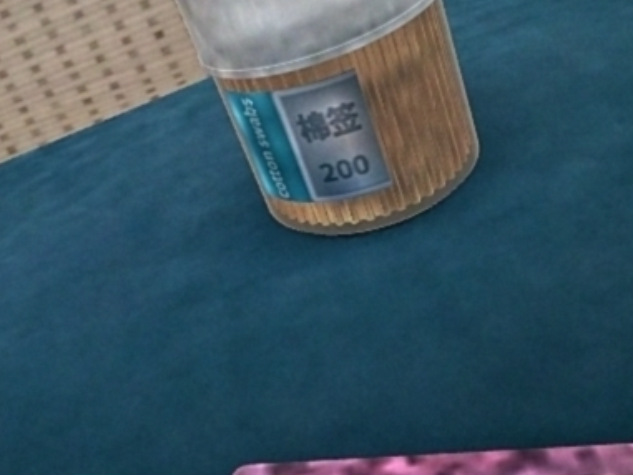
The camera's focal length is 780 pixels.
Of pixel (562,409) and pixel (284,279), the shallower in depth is pixel (562,409).
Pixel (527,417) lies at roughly 162 mm from the camera.
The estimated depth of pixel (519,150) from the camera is 240 mm.
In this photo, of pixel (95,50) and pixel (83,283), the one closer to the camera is pixel (83,283).
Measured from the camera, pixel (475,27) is 326 mm away.
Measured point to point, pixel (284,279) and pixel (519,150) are 80 mm apart.
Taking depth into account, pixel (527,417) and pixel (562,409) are 7 mm apart.
